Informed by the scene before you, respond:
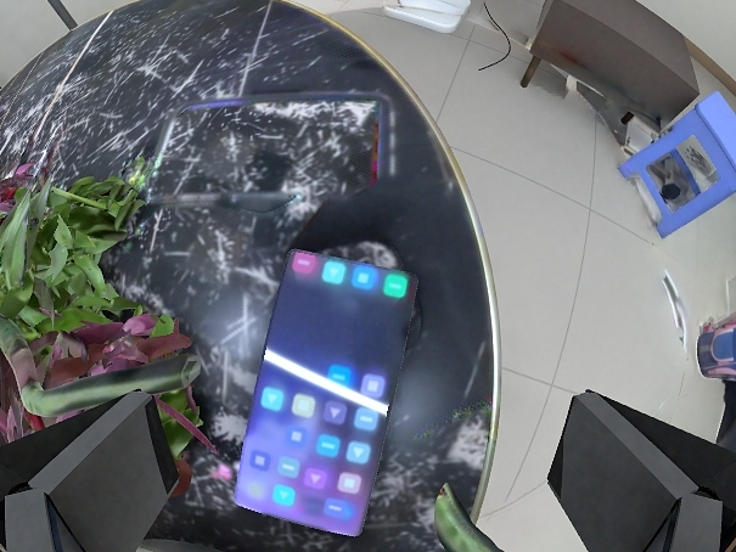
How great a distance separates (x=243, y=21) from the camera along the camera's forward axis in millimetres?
230

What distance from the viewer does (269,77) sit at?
21.1cm

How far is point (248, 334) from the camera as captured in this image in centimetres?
17.2

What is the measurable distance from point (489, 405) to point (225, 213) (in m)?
0.180

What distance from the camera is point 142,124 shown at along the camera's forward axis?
0.674 feet

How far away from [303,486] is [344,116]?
8.32 inches

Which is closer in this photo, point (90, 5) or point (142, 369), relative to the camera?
point (142, 369)

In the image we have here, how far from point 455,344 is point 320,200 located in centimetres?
10.7

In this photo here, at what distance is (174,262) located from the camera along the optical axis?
0.181 metres

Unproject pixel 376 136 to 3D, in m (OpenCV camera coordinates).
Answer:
(0.005, -0.084, 0.198)

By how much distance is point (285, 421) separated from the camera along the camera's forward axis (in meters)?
0.152

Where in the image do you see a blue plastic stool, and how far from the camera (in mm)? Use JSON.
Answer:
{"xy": [725, 181], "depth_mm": 624}

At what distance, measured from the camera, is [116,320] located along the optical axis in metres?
0.173

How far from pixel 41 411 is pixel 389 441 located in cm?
15.8

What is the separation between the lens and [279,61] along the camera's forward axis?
8.48 inches

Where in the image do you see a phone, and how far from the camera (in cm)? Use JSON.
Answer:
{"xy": [293, 438], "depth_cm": 15.0}

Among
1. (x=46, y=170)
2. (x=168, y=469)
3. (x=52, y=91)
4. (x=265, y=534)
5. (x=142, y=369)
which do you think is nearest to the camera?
(x=168, y=469)

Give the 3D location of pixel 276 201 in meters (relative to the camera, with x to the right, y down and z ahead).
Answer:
(-0.052, -0.042, 0.189)

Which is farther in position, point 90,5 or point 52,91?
point 90,5
